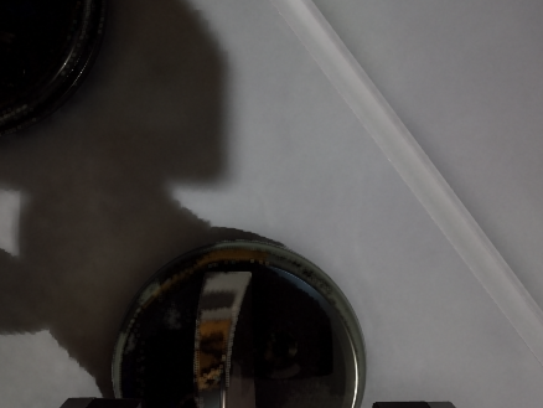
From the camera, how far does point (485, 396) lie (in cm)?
11.0

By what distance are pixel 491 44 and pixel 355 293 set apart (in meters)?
0.08

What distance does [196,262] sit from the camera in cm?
9.9

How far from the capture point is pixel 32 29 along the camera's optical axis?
93mm

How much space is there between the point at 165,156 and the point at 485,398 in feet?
0.33

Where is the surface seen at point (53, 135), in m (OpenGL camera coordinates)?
(-0.054, 0.017, -0.103)

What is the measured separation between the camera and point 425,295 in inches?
4.26

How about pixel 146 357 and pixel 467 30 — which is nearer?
pixel 146 357

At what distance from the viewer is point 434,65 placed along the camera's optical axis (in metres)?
0.12

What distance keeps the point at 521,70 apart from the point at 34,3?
129 mm

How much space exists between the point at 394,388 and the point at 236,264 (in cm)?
5.3

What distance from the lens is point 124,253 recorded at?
0.10 m

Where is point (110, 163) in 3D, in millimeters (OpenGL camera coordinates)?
(-40, 10, -104)

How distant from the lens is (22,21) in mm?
92

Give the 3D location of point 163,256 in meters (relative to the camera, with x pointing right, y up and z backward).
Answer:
(-0.027, -0.013, -0.105)

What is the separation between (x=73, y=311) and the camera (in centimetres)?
10.5

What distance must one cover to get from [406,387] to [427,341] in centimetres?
1.3

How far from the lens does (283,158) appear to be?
4.15 inches

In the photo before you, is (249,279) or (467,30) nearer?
(249,279)

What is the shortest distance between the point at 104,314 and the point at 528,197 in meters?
0.12

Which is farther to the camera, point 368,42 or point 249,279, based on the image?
point 368,42
